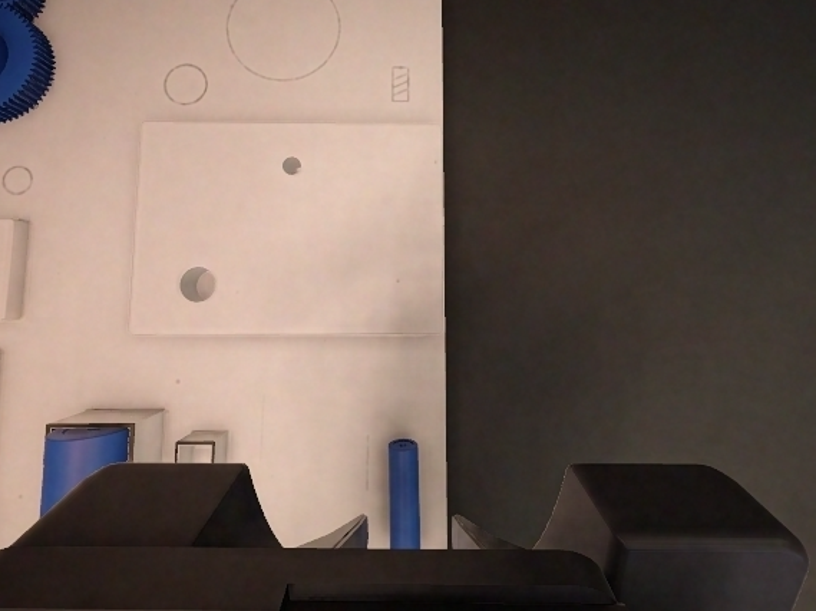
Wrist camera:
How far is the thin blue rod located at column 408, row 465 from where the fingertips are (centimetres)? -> Around 2.9 cm to the thin blue rod located at column 408, row 465.
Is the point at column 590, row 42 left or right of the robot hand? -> That's right.
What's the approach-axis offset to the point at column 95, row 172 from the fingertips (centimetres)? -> About 8.6 cm along the axis.
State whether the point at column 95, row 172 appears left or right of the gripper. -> Left, as far as I can tell.
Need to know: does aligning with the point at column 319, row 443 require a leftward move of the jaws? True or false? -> True.
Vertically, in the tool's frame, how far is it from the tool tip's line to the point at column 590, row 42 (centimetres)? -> It's 20.6 cm up.
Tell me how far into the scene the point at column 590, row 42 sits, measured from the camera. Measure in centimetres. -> 20.3 cm.
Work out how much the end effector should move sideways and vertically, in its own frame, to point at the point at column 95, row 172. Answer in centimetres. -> To center the point at column 95, row 172 on the tool axis, the gripper moves 16.7 cm left and 13.2 cm up.
